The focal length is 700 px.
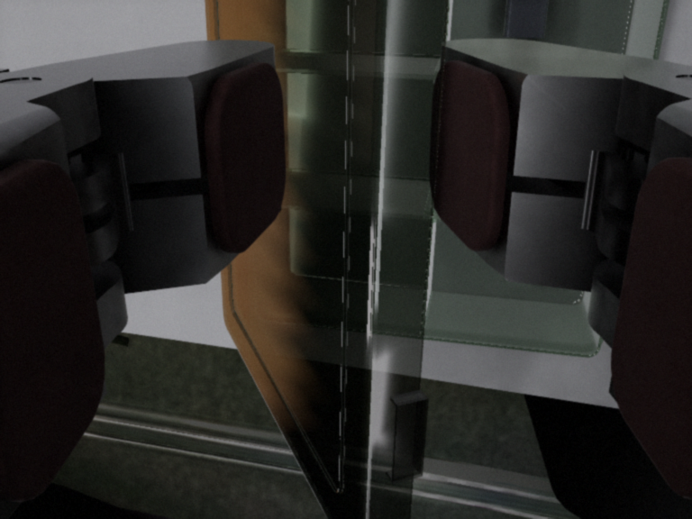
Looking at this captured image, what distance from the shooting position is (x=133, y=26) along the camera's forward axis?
28.0cm

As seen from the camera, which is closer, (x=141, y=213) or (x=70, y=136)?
(x=70, y=136)

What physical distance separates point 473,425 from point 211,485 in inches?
19.86

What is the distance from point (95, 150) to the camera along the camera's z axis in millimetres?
101

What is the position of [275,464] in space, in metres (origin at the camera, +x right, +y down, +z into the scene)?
(-0.120, 0.349, 1.192)

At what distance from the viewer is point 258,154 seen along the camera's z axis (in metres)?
0.122

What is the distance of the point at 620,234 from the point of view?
9.3 cm

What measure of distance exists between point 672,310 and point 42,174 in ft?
0.197

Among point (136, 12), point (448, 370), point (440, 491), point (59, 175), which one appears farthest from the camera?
point (440, 491)

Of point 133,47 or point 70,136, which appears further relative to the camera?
point 133,47

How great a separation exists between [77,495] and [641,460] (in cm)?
104.7

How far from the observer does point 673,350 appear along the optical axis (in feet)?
0.215

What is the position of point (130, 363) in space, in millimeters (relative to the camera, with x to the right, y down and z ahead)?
(-376, 181, 1219)

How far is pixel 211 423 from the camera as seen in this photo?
1214 mm

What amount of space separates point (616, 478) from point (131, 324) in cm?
68.6

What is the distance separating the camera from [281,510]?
1289mm

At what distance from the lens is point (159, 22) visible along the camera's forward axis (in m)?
0.277

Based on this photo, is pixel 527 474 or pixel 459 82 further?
pixel 527 474

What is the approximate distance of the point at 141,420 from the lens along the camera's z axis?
1212 millimetres

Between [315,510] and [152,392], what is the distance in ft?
1.195

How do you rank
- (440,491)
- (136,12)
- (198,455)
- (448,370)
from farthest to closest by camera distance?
(198,455)
(440,491)
(448,370)
(136,12)

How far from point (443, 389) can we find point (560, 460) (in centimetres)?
31.1

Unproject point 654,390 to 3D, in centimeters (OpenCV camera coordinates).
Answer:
(3.1, 1.3, 6.9)
